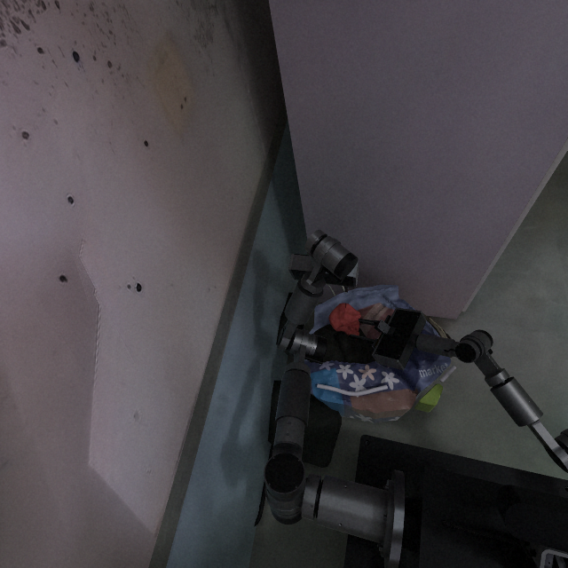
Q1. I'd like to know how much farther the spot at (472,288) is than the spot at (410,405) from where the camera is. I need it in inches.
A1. 7.8 inches.

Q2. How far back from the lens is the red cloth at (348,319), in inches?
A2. 44.7 inches.

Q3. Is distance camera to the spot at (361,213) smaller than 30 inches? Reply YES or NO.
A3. NO.

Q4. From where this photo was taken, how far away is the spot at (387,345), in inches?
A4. 37.6 inches.

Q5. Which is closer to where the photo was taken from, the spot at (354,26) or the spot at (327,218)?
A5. The spot at (354,26).

